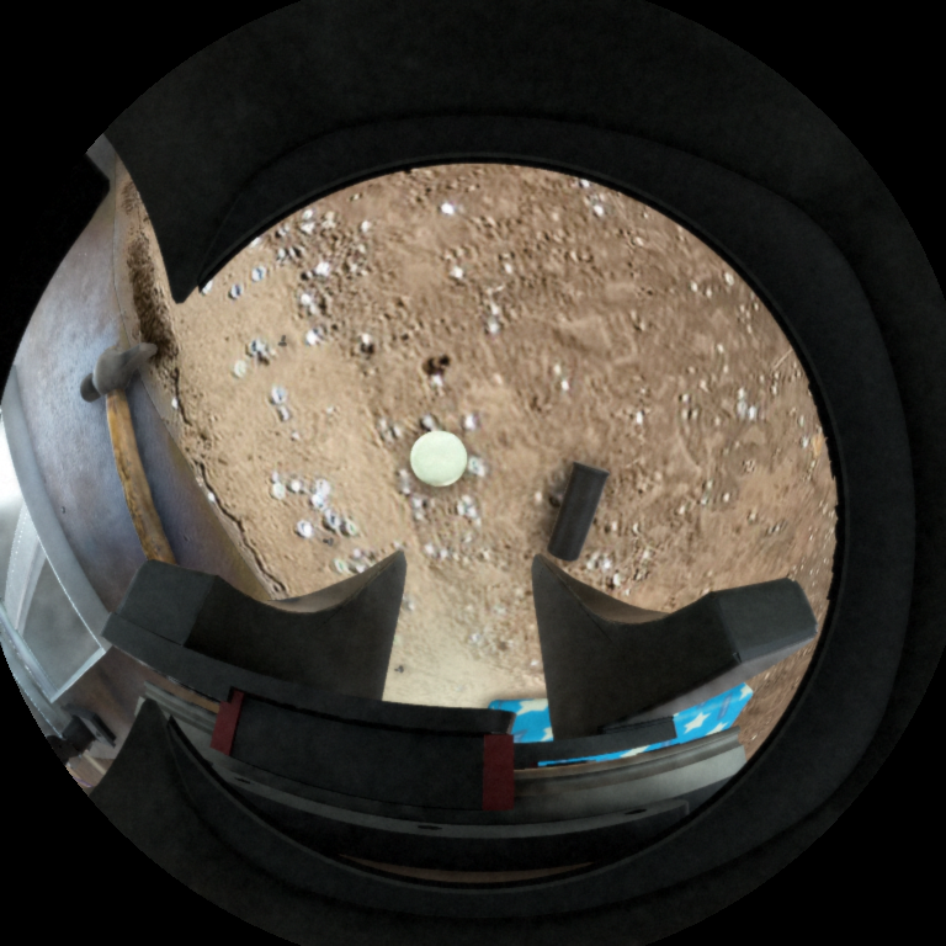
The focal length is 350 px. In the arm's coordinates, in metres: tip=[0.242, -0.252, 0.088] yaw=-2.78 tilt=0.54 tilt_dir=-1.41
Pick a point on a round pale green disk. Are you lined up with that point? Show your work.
Round pale green disk: at (430, 461)
Where the gripper would land: (457, 496)
Offset right in the picture ≈ -0.017 m
Offset up in the picture ≈ 0.025 m
Picture right, in the arm's axes = (cos(yaw), sin(yaw)) = (cos(-2.78), sin(-2.78)) = (-0.935, -0.354)
Picture up, in the arm's axes = (-sin(yaw), cos(yaw)) = (0.354, -0.935)
Move = offset right × picture right + offset up × picture up = -0.017 × (-0.935, -0.354) + 0.025 × (0.354, -0.935) = (0.025, -0.017) m
Target = tip + move = (0.242, -0.252) + (0.025, -0.017) = (0.267, -0.269) m
Distance to move = √(0.025² + (-0.017)²) = 0.030 m
Lined up (within 0.02 m)? 0.030 ≥ 0.02, so no
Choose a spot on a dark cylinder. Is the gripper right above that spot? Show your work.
Dark cylinder: at (579, 505)
Where the gripper would land: (457, 496)
Offset right in the picture ≈ 0.073 m
Offset up in the picture ≈ 0.001 m
Picture right, in the arm's axes = (cos(yaw), sin(yaw)) = (cos(-2.78), sin(-2.78)) = (-0.935, -0.354)
Picture up, in the arm's axes = (-sin(yaw), cos(yaw)) = (0.354, -0.935)
Move = offset right × picture right + offset up × picture up = 0.073 × (-0.935, -0.354) + 0.001 × (0.354, -0.935) = (-0.068, -0.027) m
Target = tip + move = (0.242, -0.252) + (-0.068, -0.027) = (0.174, -0.279) m
Distance to move = √((-0.068)² + (-0.027)²) = 0.073 m
Lined up (within 0.02 m)? 0.073 ≥ 0.02, so no
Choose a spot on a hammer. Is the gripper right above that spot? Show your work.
Hammer: at (112, 378)
Where the gripper would land: (457, 496)
Offset right in the picture ≈ -0.265 m
Offset up in the picture ≈ 0.096 m
Picture right, in the arm's axes = (cos(yaw), sin(yaw)) = (cos(-2.78), sin(-2.78)) = (-0.935, -0.354)
Picture up, in the arm's axes = (-sin(yaw), cos(yaw)) = (0.354, -0.935)
Move = offset right × picture right + offset up × picture up = -0.265 × (-0.935, -0.354) + 0.096 × (0.354, -0.935) = (0.282, 0.004) m
Target = tip + move = (0.242, -0.252) + (0.282, 0.004) = (0.524, -0.248) m
Distance to move = √(0.282² + 0.004²) = 0.282 m
Lined up (within 0.02 m)? 0.282 ≥ 0.02, so no
